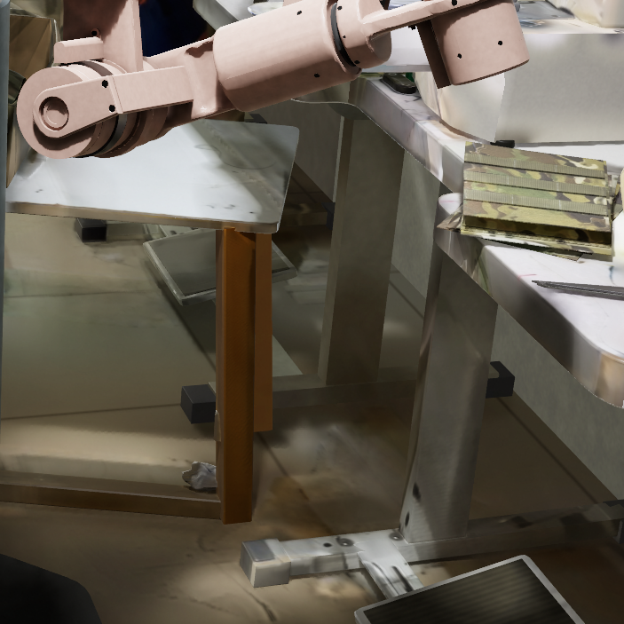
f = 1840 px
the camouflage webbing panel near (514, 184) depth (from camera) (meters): 1.7
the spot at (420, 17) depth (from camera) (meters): 1.3
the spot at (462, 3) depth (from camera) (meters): 1.3
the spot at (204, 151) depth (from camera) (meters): 2.5
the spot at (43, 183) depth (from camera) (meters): 2.3
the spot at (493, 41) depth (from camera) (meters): 1.3
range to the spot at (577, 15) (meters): 1.8
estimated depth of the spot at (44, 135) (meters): 1.3
